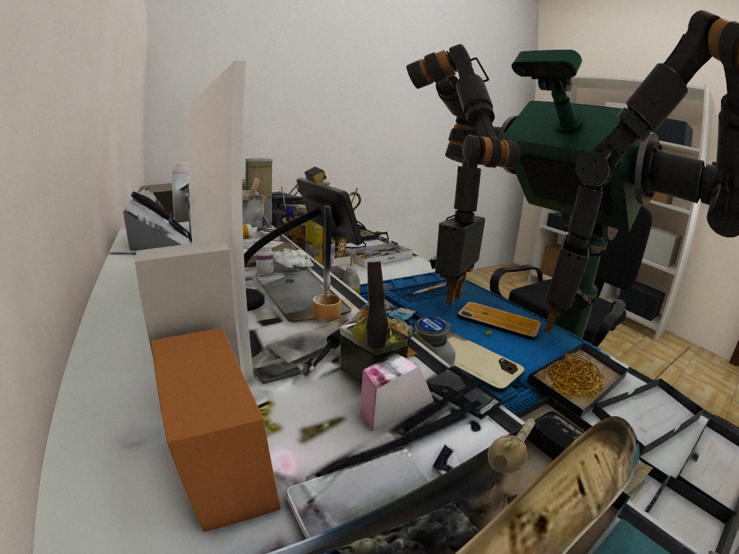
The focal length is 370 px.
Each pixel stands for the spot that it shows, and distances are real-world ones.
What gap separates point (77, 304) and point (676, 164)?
41.07 inches

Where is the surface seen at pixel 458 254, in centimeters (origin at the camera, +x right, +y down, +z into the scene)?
(15.0, -3.7, 61.6)

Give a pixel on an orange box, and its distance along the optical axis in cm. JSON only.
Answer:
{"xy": [221, 408], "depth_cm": 17.2}

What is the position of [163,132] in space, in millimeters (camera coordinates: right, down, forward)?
(-1092, -767, 1678)

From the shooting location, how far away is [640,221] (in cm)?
153.1

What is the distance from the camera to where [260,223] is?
0.742 meters

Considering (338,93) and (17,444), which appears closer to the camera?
(17,444)

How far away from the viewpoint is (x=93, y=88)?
0.448m

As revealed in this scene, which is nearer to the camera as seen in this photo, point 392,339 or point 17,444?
point 17,444

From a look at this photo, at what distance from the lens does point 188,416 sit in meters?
0.163

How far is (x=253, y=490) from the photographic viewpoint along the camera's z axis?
178 millimetres

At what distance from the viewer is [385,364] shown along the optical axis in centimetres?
28.0

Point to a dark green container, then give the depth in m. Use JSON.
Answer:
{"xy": [361, 355], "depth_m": 0.311}

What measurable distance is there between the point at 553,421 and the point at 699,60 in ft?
1.828

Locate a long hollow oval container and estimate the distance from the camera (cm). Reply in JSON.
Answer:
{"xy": [575, 475], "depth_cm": 17.6}

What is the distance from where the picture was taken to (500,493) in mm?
206

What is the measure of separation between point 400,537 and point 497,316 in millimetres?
563

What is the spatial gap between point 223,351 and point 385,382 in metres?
0.113

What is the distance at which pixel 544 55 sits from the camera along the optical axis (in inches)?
23.99

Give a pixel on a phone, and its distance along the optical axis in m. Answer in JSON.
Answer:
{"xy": [480, 311], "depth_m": 0.694}

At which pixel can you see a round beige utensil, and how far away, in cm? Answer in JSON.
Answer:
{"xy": [503, 454], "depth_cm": 17.4}
